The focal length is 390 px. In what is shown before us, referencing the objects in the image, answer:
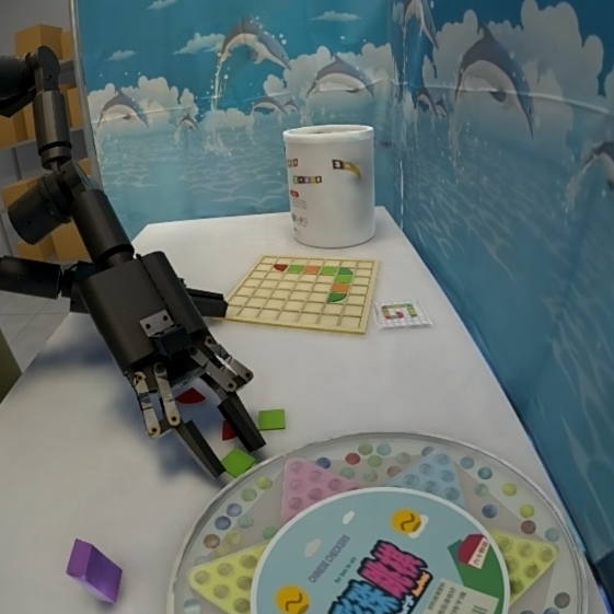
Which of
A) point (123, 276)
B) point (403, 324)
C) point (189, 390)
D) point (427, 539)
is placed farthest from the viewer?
point (403, 324)

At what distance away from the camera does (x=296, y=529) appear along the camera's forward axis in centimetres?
24.9

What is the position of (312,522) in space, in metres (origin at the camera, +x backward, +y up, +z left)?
(-0.253, -0.157, -0.005)

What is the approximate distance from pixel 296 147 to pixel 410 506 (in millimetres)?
604

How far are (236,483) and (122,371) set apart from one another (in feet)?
0.45

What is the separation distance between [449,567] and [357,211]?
610 mm

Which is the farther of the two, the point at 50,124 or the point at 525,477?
the point at 50,124

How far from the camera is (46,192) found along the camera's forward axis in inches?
13.43

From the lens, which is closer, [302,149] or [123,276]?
[123,276]

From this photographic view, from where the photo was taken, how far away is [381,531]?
9.53 inches

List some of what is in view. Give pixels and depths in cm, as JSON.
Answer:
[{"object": "white bucket lid", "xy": [304, 137], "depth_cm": 63.5}, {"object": "white shape sorter bucket", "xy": [324, 192], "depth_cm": 67.8}, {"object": "beige grid board", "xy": [275, 299], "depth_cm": 58.3}, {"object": "purple block", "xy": [105, 584], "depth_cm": 20.2}]

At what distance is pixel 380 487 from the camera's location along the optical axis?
27.5cm

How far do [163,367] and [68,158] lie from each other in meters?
0.53

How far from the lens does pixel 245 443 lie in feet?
1.12

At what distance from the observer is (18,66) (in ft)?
1.58

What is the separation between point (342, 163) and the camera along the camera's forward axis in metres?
0.65

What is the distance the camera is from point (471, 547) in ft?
0.72

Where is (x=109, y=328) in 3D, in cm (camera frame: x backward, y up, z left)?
(-31.1, -2.3, 17.3)
